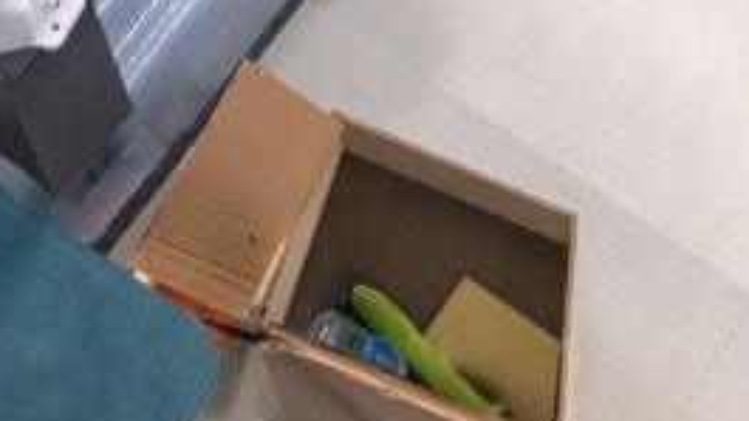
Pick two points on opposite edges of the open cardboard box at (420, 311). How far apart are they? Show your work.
True size ≈ 52.9 cm
Edge pixels: (166, 193), (578, 385)
Size in the image = sqrt((578 - 166)^2 + (385 - 193)^2) = 455 px
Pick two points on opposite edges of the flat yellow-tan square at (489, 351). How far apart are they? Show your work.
True size ≈ 16.8 cm
Edge pixels: (438, 316), (553, 396)
Size in the image = sqrt((553 - 438)^2 + (396 - 316)^2) = 140 px
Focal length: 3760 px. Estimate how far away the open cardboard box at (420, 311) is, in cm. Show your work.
Depth = focal length * true size / size in the image = 3760 * 52.9 / 455 = 437.2 cm
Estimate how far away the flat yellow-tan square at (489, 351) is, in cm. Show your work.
Depth = focal length * true size / size in the image = 3760 * 16.8 / 140 = 451.2 cm
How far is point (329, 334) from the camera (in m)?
4.36
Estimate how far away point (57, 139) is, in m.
4.28
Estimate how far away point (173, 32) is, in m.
4.45
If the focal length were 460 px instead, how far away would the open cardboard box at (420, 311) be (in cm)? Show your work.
Depth = focal length * true size / size in the image = 460 * 52.9 / 455 = 53.5 cm
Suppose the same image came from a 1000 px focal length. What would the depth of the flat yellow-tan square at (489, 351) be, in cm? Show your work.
Depth = focal length * true size / size in the image = 1000 * 16.8 / 140 = 120.0 cm
